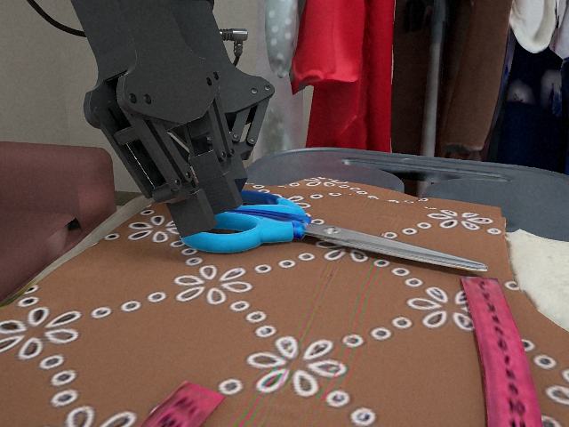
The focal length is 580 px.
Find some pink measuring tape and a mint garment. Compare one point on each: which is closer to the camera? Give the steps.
Pink measuring tape: at (507, 383), depth ≈ 21.2 cm
Mint garment: at (277, 34), depth ≈ 70.6 cm
Comparison: 21.2 < 70.6
Closer: pink measuring tape
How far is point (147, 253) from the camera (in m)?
0.30
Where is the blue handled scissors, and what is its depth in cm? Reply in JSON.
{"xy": [271, 219], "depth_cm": 32.4}
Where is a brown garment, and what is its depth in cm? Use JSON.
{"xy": [475, 101], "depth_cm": 75.3}
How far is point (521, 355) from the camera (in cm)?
22.7
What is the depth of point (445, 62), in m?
0.94
